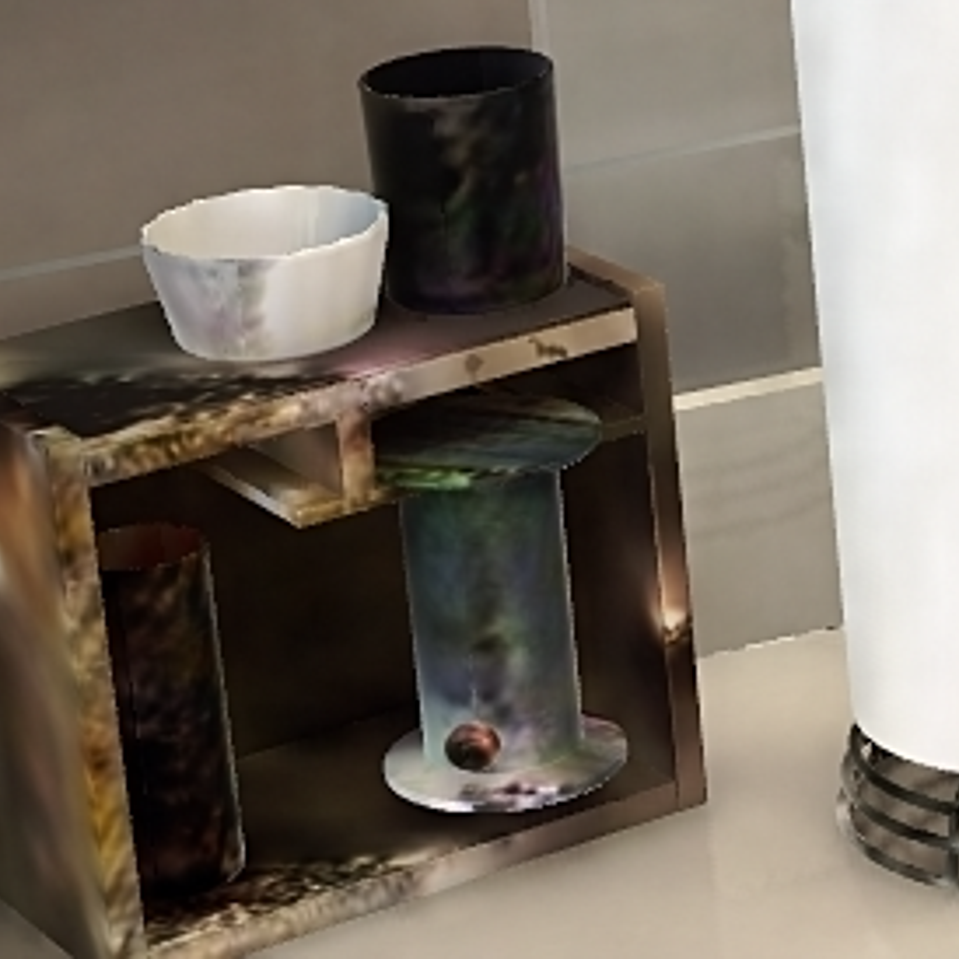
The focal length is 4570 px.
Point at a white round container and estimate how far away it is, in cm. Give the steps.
Position in the image: (260, 267)
Edge pixels: (154, 286), (381, 263)
Span in the image = √((381 − 154)² + (286 − 263)²) = 228 px
Actual span ≈ 7.8 cm
Depth = focal length × actual span ÷ span in the image = 4570 × 7.8 ÷ 228 = 156.3 cm
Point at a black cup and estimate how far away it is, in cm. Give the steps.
Position in the image: (470, 204)
Edge pixels: (374, 192), (559, 169)
Span in the image = √((559 − 374)² + (192 − 169)²) = 186 px
Actual span ≈ 6.5 cm
Depth = focal length × actual span ÷ span in the image = 4570 × 6.5 ÷ 186 = 159.7 cm
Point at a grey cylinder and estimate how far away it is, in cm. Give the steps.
Position in the image: (502, 701)
Edge pixels: (490, 395), (508, 811)
Span in the image = √((508 − 490)² + (811 − 395)²) = 416 px
Actual span ≈ 14.7 cm
Depth = focal length × actual span ÷ span in the image = 4570 × 14.7 ÷ 416 = 161.5 cm
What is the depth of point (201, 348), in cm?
157.1
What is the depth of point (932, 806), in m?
1.573
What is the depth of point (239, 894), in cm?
159.1
